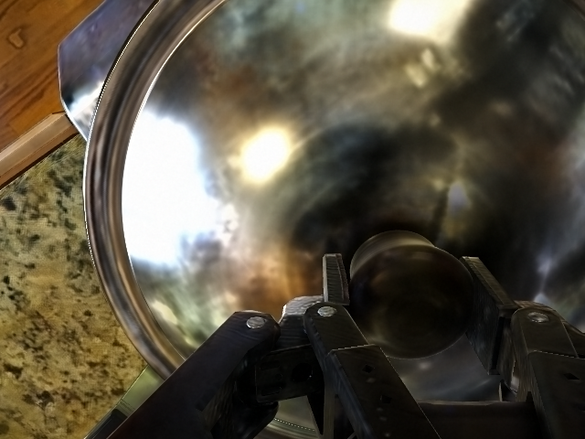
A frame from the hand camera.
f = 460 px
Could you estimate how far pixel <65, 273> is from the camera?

34.4cm.

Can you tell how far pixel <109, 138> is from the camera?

20.0cm.

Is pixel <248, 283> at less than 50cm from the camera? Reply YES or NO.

YES.

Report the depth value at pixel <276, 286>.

18.1cm.

